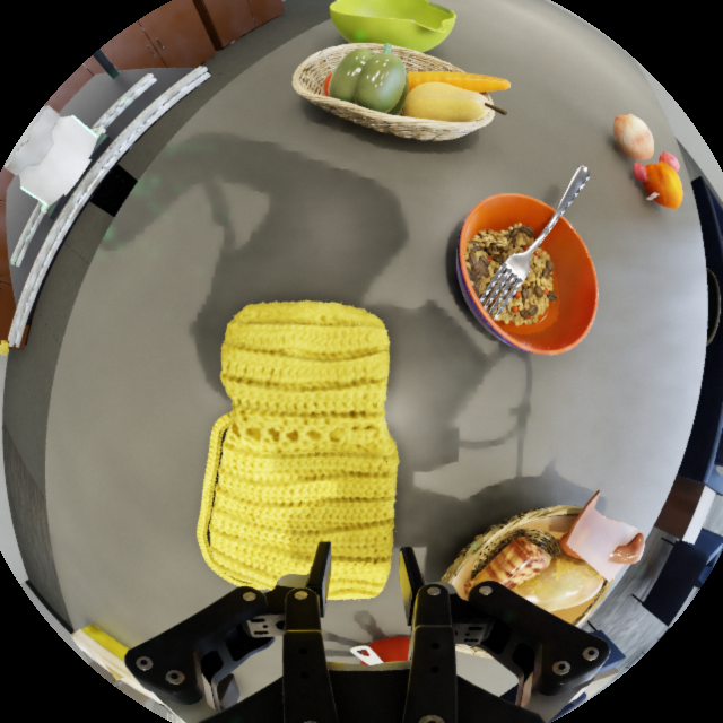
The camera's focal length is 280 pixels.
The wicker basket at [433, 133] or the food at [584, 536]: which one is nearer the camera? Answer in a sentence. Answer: Comparing how far the wicker basket at [433, 133] and the food at [584, 536] are from the camera, the nearer is the food.
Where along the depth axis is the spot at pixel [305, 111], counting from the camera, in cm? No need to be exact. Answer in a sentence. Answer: In this image, the depth of the spot at pixel [305, 111] is roughly 25 cm.
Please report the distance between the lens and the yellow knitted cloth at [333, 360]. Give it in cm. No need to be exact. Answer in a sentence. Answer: From the lens, the yellow knitted cloth at [333, 360] is about 21 cm away.
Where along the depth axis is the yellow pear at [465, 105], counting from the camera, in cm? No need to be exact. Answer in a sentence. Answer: The distance between the lens and the yellow pear at [465, 105] is 16 cm.
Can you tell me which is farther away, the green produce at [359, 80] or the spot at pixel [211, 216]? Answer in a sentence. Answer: Looking at the green produce at [359, 80] and the spot at pixel [211, 216], the one further back is the spot at pixel [211, 216].
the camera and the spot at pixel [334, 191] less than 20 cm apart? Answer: no
